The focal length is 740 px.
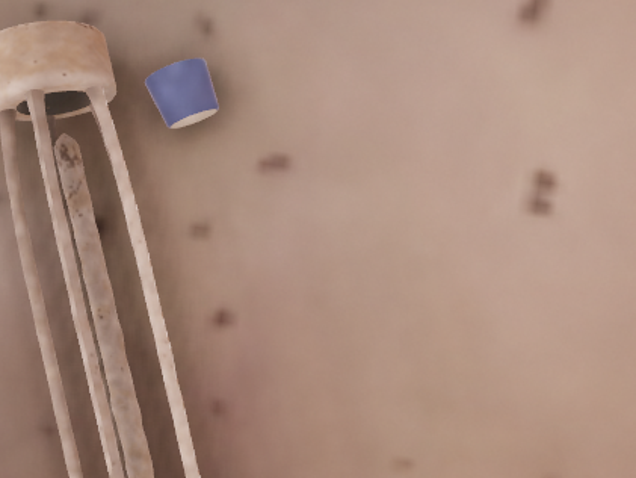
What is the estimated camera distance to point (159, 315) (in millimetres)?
210

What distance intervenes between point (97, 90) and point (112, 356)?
76 millimetres

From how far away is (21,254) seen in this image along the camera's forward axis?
0.213m

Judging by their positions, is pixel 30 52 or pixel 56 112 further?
pixel 56 112

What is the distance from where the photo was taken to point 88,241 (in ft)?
0.707

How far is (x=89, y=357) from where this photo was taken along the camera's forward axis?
19.8cm

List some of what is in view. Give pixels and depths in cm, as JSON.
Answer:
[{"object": "blue cap", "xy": [183, 102], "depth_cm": 22.0}]

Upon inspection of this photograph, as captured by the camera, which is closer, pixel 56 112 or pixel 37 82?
pixel 37 82

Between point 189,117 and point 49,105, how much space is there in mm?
45

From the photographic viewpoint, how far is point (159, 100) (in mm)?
223

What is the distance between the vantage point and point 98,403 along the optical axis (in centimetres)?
19.8

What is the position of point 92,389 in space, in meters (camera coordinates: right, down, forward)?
(-0.060, 0.040, 0.198)

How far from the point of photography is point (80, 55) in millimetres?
210

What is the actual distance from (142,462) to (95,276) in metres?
0.055

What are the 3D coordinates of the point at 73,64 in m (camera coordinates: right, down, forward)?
(-0.068, -0.048, 0.207)

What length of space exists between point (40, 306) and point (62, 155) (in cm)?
4.4

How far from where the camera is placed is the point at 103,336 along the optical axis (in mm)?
214
